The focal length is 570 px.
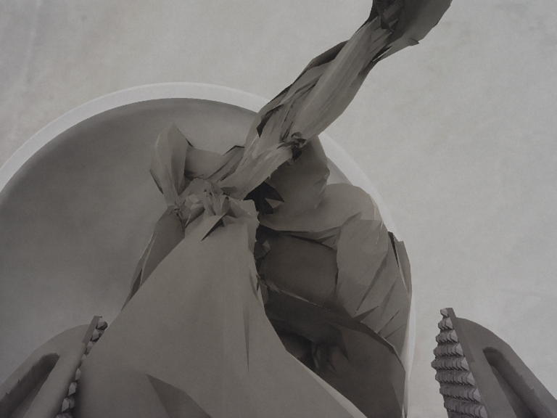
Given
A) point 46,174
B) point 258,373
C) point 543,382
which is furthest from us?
point 543,382

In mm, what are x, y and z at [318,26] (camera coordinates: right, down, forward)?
(37, -168, 523)

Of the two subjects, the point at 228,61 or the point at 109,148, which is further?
the point at 228,61

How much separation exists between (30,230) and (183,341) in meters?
0.28

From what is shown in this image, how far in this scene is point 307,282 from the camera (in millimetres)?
136

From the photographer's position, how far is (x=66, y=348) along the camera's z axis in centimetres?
8.3

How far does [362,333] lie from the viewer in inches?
5.12

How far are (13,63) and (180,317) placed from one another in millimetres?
534

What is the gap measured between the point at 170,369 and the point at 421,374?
0.48 metres

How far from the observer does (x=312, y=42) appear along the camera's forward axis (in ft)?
1.72

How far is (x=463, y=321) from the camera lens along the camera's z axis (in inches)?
3.42

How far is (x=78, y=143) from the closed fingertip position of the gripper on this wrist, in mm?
230

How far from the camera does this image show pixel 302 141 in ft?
0.38

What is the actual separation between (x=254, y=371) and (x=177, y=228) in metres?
0.08

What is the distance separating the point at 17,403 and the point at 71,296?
32.2 centimetres

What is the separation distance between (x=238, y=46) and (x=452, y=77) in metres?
0.20

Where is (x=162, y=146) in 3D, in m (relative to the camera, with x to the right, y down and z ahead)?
(-0.029, -0.015, 0.142)

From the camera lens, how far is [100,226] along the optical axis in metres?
0.40

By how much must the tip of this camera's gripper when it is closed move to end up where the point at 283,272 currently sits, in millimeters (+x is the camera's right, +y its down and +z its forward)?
(3, -7, 43)

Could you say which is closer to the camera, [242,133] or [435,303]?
[242,133]

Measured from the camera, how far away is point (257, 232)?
0.435 ft

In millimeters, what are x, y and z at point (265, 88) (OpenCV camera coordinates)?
(-12, -111, 522)

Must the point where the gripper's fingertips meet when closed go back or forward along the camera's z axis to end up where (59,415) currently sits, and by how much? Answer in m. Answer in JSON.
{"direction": "back", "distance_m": 0.019}

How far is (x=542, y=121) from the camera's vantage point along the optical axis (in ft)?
1.69

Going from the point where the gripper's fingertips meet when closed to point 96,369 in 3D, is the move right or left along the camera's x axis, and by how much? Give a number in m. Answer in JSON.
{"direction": "left", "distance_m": 0.023}

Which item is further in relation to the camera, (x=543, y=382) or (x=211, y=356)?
(x=543, y=382)

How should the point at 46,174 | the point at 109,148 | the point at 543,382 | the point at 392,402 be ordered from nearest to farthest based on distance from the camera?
the point at 392,402
the point at 46,174
the point at 109,148
the point at 543,382
